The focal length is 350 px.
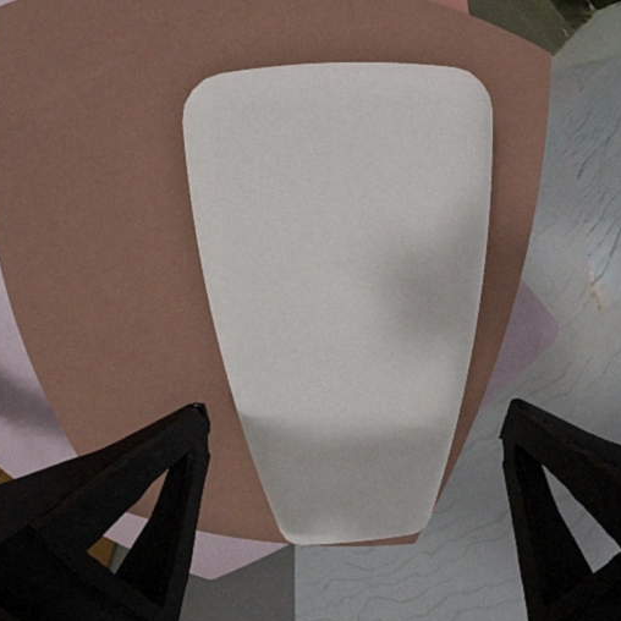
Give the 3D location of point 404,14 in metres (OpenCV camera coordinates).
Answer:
(0.022, -0.074, 0.061)

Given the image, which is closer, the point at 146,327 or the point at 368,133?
the point at 368,133

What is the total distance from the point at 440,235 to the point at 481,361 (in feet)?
0.205

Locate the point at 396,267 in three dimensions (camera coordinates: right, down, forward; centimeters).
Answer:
(1.8, -0.9, 7.1)

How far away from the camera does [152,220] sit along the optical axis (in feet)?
0.288

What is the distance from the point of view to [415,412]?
0.091 metres

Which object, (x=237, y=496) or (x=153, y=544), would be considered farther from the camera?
(x=237, y=496)

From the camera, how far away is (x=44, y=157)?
77mm

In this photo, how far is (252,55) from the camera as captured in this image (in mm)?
68

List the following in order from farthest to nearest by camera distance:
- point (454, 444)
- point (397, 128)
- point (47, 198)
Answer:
point (454, 444) → point (47, 198) → point (397, 128)

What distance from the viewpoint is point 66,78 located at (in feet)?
0.220

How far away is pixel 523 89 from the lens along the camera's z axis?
6.8 cm

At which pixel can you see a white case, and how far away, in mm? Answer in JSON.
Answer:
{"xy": [333, 231], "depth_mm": 68}

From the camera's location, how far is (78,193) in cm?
8.3

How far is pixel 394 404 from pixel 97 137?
0.112 metres

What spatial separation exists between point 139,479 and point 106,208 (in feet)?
0.239

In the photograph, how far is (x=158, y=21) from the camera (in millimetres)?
62

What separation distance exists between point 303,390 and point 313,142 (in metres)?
0.059
